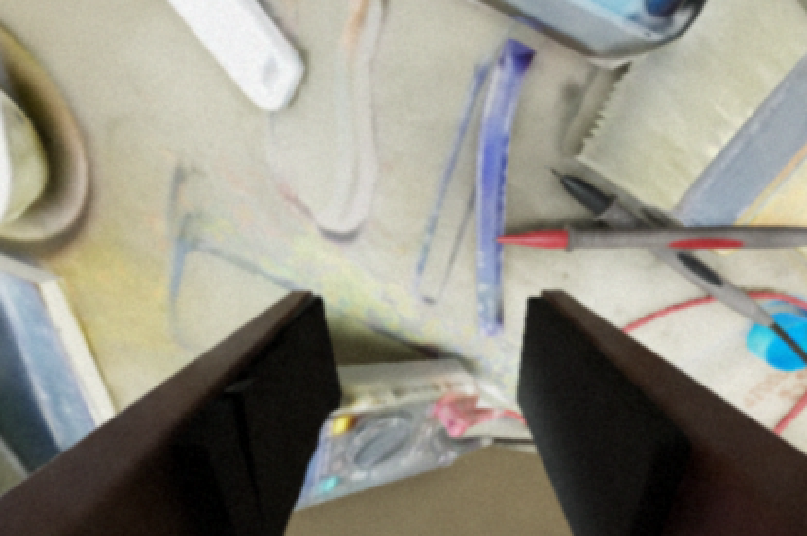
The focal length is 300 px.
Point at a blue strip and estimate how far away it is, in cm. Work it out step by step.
Location: (496, 158)
Edge pixels: (479, 335), (513, 38)
Apparent size = √((513 − 479)² + (335 − 38)²) = 299 px
Actual size ≈ 14.5 cm
Distance from the camera = focal length × actual size / apparent size = 300 × 14.5 / 299 = 14.5 cm
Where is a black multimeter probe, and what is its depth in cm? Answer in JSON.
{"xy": [714, 290], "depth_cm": 15.2}
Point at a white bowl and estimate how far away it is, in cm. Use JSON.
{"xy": [16, 150], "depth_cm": 14.7}
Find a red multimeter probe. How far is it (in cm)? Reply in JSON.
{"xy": [714, 232], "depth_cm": 13.4}
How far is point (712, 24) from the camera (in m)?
0.117
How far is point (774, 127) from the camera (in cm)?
12.5
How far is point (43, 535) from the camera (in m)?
0.019
